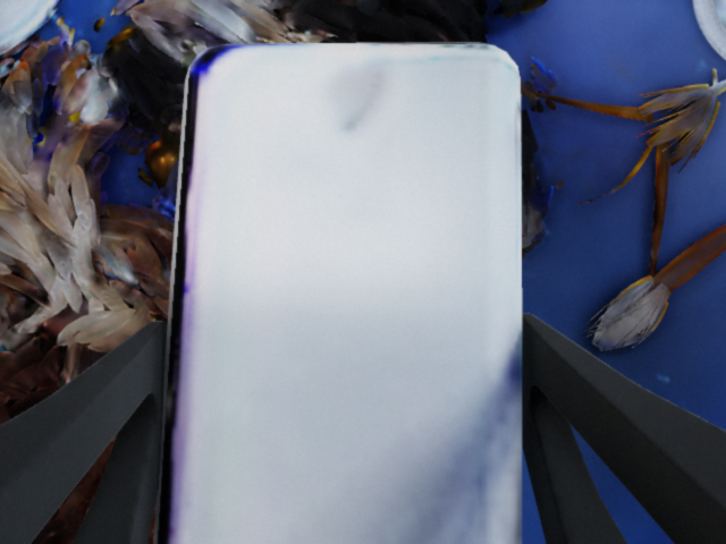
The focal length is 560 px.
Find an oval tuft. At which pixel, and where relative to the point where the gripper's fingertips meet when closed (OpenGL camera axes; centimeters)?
[650, 303], offset (15.0, -0.2, -17.3)

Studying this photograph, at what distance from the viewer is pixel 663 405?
7.9 cm

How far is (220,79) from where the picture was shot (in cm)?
11.3

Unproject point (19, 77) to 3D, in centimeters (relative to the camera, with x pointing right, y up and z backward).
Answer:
(-16.4, 9.3, -26.0)

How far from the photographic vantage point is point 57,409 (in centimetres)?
7.7

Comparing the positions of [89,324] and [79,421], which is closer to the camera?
[79,421]

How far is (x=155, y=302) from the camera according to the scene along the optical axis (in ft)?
0.80

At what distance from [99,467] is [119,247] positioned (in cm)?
10.2

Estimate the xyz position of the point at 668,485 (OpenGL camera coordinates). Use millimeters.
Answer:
(36, -25, -67)

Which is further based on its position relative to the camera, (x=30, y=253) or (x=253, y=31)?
(x=253, y=31)

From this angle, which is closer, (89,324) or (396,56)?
(396,56)

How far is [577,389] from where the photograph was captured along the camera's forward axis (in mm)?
88

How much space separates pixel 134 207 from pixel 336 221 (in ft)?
0.66

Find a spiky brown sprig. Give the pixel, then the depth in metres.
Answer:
(700, 127), 0.300 metres

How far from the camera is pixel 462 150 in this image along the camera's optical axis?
11.0 cm

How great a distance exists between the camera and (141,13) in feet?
0.93

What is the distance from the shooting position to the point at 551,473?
102 millimetres

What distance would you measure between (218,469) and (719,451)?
7.9 centimetres

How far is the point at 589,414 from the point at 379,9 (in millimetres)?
244
